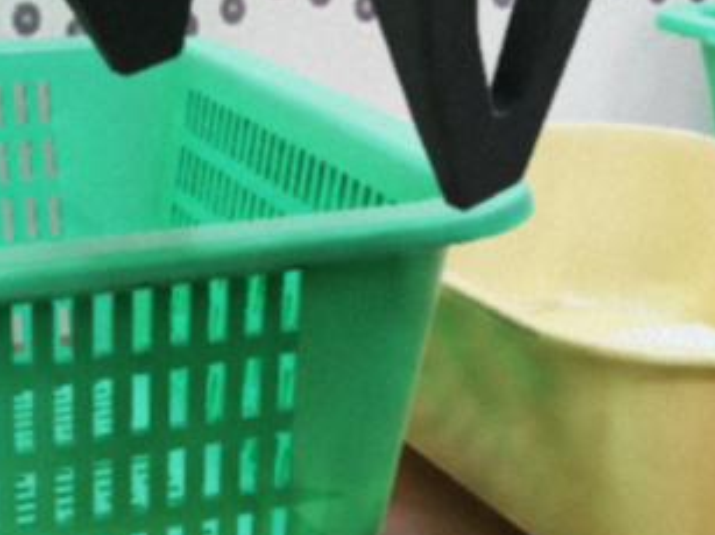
From this vantage point, how far off is the point at x=36, y=105?
[A] 97.9 centimeters
[B] 53.4 centimeters
[B]
From this vantage point, how far off is the point at x=678, y=275?
[A] 30.2 centimeters
[B] 58.2 centimeters
[B]
From this vantage point, how far off is the point at x=231, y=454?
[A] 123.3 centimeters
[B] 64.5 centimeters
[C] 17.6 centimeters
[D] 33.7 centimeters
[D]
